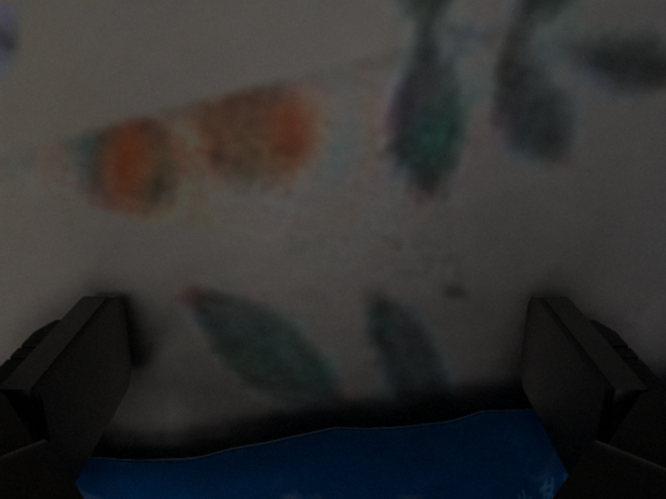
Along the camera's viewing axis, the spot at pixel x=293, y=488 is 12.6cm out.
Between the spot at pixel x=319, y=2 and the spot at pixel x=455, y=294, the lens is nearest to the spot at pixel x=319, y=2.
In this image, the depth of the spot at pixel x=315, y=432 is roughly 13.2cm.
